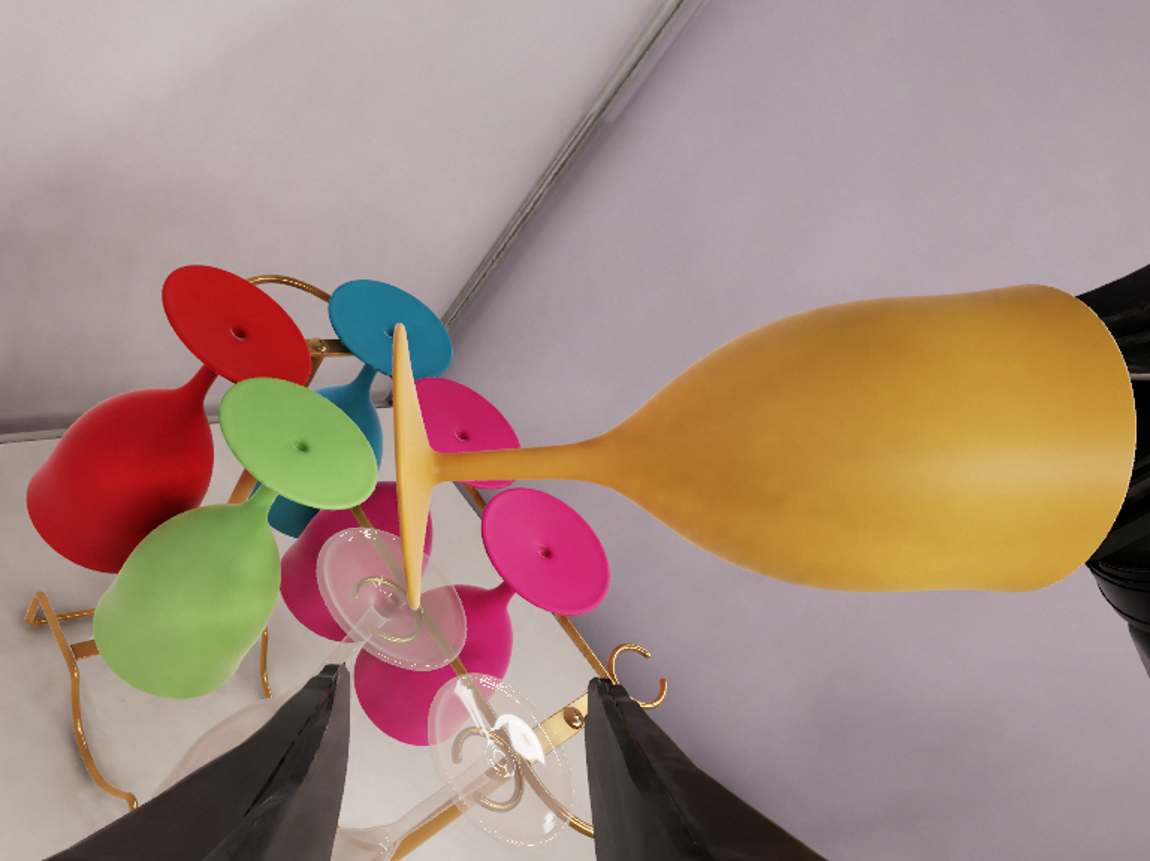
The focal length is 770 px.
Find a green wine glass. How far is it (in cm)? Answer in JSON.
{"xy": [217, 570], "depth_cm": 36.7}
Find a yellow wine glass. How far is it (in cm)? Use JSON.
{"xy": [1014, 416], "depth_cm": 17.2}
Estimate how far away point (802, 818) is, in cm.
87.7
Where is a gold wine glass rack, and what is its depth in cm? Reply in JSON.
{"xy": [74, 671], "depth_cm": 51.9}
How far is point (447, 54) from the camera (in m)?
0.665
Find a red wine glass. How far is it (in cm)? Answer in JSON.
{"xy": [105, 502], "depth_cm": 39.6}
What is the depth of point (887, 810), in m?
0.819
